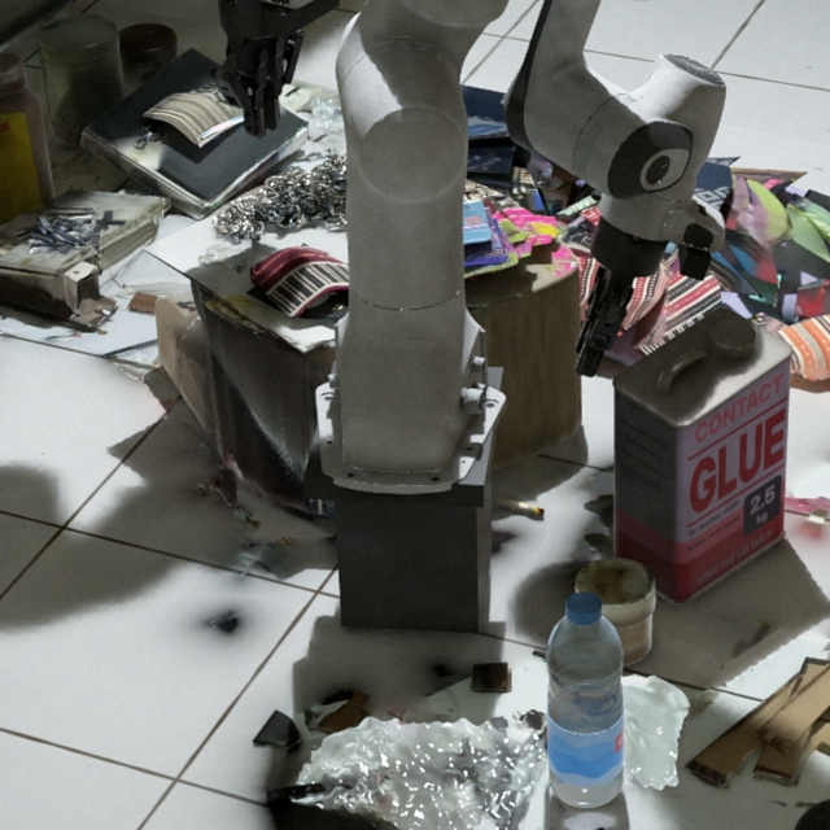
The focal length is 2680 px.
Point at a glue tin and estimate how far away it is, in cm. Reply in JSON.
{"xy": [720, 431], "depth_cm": 264.0}
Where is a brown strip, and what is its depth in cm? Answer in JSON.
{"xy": [726, 746], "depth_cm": 254.2}
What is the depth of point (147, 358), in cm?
314.1
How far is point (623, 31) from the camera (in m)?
3.772
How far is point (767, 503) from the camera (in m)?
2.754
